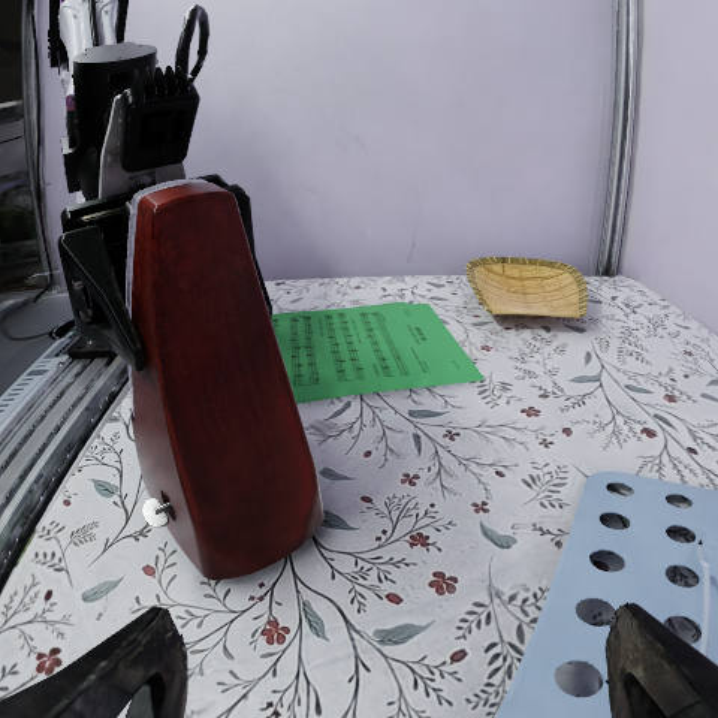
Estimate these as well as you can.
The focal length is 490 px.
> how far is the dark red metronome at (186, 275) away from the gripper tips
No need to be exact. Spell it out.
sixteen centimetres
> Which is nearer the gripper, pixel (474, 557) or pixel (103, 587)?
pixel (474, 557)
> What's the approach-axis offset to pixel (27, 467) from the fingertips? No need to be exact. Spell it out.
twenty-one centimetres
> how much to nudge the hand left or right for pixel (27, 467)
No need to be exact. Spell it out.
thirty-one centimetres to the left
